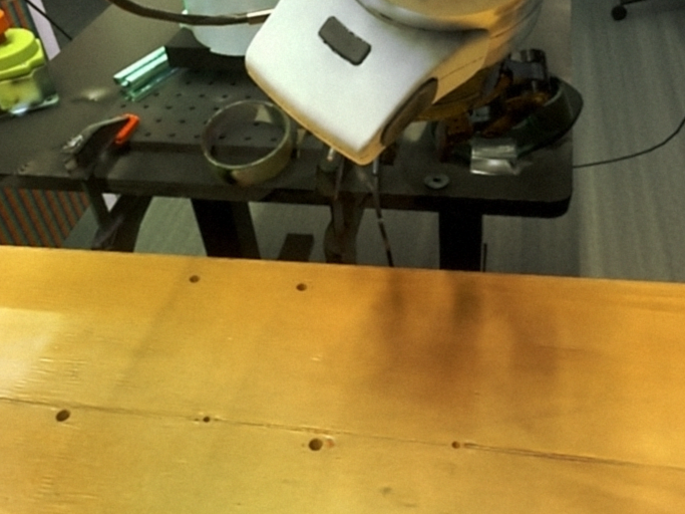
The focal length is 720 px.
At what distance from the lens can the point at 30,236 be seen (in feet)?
5.41

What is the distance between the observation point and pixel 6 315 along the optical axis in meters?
0.52

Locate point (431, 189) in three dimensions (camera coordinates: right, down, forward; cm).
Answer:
(7.5, -5.6, 60.1)

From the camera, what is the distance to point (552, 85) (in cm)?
63.7

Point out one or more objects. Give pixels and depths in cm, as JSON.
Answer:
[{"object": "tape roll", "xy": [224, 118], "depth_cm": 66.7}]

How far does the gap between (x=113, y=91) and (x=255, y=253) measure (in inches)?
23.34

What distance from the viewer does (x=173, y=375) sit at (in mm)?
456

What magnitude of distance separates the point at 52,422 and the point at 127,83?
16.00 inches

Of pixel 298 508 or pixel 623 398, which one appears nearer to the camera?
pixel 298 508

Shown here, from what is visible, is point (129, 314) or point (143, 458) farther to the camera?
point (129, 314)

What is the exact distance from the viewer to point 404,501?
1.227 ft

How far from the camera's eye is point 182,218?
6.704 ft

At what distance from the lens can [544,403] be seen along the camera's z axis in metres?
0.41

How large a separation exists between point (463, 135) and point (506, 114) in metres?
0.03

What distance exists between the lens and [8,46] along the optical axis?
0.76 meters

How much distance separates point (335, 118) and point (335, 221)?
34.3 centimetres

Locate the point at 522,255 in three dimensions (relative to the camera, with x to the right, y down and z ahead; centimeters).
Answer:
(44.6, -0.4, 178.3)

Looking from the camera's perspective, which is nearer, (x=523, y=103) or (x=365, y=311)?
(x=523, y=103)
